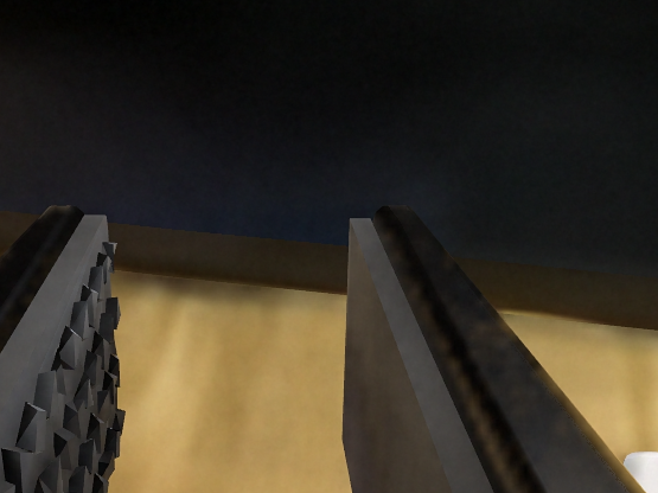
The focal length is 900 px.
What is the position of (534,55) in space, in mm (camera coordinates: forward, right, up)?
(166, 37, 35)

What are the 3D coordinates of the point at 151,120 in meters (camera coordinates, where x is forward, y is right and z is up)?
(0.164, -0.033, 0.023)

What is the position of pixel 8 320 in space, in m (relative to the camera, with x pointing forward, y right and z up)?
(0.059, -0.021, -0.005)

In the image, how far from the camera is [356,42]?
0.561 feet

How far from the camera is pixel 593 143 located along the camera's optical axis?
154 mm

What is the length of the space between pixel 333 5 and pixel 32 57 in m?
0.06

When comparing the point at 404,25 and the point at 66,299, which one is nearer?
the point at 66,299

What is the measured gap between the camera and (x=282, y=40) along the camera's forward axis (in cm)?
17.3

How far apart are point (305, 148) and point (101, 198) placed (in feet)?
0.12

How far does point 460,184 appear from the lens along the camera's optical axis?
0.15m

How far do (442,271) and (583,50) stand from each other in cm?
11.0

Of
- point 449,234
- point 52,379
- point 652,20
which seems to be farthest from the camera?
point 652,20

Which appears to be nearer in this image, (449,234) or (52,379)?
(52,379)

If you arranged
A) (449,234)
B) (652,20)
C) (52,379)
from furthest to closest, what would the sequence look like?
1. (652,20)
2. (449,234)
3. (52,379)

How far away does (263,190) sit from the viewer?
15.4 centimetres

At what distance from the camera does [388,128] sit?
0.16m

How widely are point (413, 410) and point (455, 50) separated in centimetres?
12.5

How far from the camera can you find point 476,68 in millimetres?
165

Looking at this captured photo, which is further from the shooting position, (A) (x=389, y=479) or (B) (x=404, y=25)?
(B) (x=404, y=25)

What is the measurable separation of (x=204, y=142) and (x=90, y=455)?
9.6cm

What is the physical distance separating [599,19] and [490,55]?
22mm

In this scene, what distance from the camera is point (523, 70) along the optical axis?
0.16 m

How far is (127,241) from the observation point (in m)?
0.16
